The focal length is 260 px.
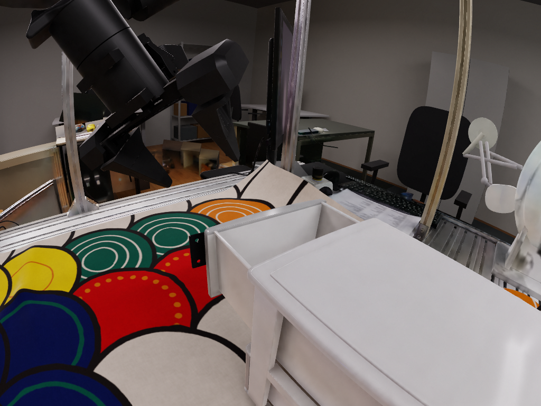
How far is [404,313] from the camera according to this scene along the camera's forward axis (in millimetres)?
149

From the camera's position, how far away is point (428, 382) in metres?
0.10

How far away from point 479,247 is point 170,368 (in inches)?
32.47

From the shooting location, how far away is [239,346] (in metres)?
0.33

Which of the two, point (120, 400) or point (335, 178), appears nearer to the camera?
point (120, 400)

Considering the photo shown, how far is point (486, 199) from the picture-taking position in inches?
22.53

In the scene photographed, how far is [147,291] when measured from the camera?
0.40m

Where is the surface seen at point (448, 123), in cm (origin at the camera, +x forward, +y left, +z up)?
(52.9, -43.6, 19.4)

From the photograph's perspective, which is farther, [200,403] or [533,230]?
[533,230]

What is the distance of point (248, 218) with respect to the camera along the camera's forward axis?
280 mm

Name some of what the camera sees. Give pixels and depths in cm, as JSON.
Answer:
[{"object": "black keyboard", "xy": [370, 194], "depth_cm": 83.3}]

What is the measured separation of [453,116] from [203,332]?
2.296 ft

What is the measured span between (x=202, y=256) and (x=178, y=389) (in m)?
0.17

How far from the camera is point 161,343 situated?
12.22 inches

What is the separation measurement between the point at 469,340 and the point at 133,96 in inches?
11.66

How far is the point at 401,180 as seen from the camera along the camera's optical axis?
1.62 meters

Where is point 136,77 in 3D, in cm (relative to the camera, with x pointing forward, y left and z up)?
(17.0, 10.3, 9.6)

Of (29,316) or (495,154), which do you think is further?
(495,154)
